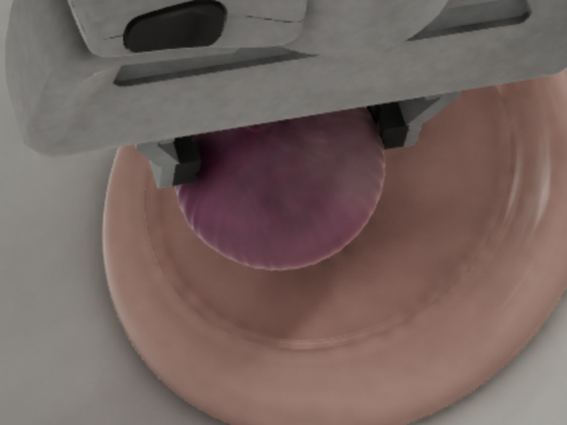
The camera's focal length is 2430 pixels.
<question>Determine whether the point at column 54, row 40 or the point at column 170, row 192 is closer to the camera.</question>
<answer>The point at column 54, row 40</answer>
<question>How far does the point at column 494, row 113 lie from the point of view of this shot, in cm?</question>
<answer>~92cm</answer>
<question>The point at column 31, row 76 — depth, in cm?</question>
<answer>~78cm</answer>
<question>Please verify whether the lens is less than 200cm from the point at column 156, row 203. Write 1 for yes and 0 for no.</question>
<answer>1</answer>
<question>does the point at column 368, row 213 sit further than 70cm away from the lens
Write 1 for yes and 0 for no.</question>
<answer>1</answer>
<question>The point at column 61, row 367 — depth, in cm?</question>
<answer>~96cm</answer>
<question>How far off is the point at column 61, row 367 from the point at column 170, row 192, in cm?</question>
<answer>~8cm</answer>
